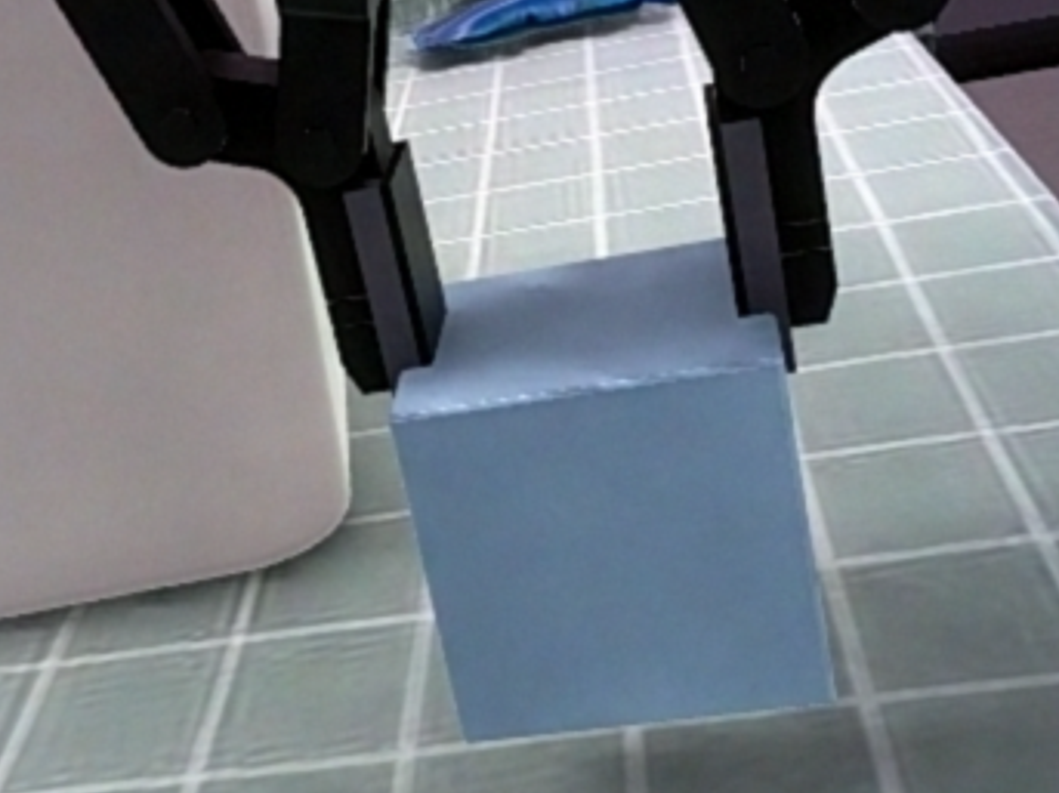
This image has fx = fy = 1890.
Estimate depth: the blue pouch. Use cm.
82.9 centimeters
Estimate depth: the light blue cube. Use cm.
25.0 centimeters
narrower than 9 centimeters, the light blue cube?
yes
